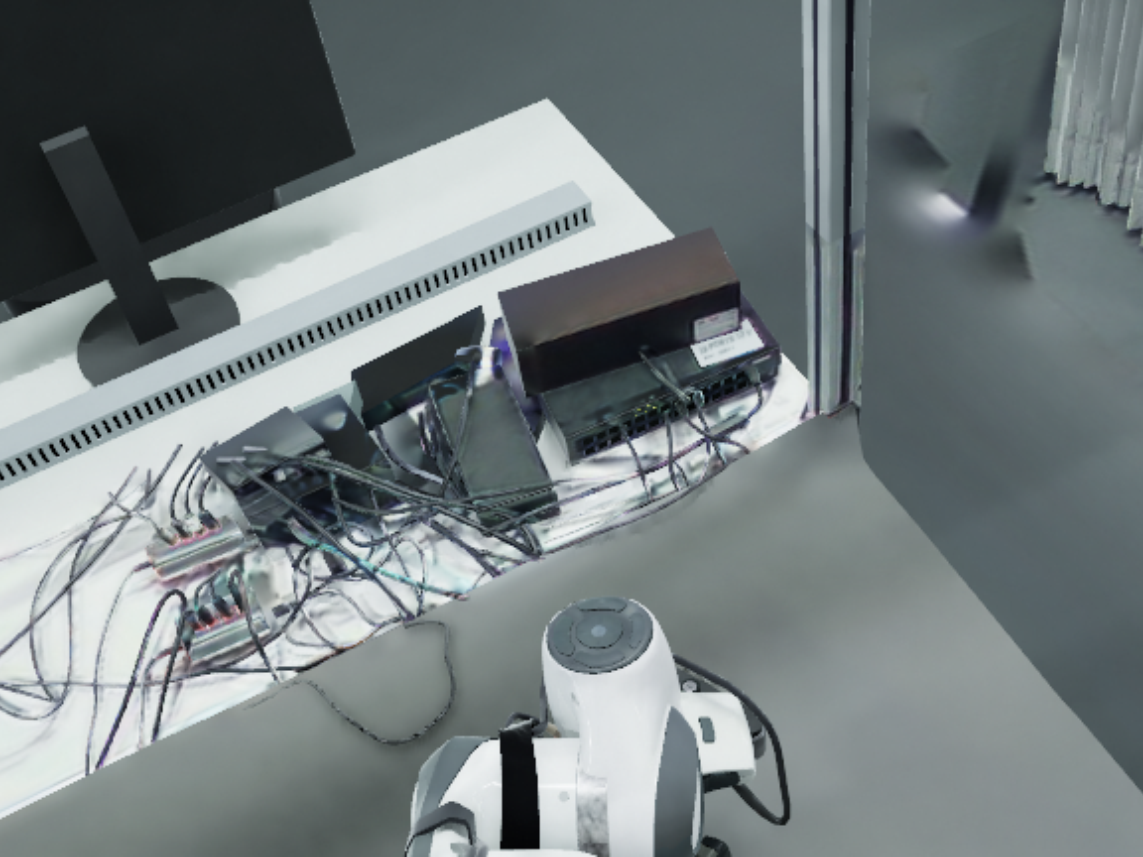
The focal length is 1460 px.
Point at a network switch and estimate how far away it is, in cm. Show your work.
Pixel: (733, 362)
Edge pixels: (555, 436), (769, 329)
Size in pixels = √((769 − 555)² + (436 − 329)²) = 239 px
Physical size ≈ 26.3 cm
Depth = focal length × physical size / size in pixels = 1460 × 26.3 / 239 = 160.7 cm
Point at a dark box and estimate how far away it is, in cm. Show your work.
Pixel: (574, 304)
Edge pixels: (510, 345), (737, 275)
Size in pixels = √((737 − 510)² + (345 − 275)²) = 238 px
Physical size ≈ 25.1 cm
Depth = focal length × physical size / size in pixels = 1460 × 25.1 / 238 = 154.0 cm
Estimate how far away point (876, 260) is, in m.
2.766
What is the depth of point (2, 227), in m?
1.591
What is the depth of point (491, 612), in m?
1.419
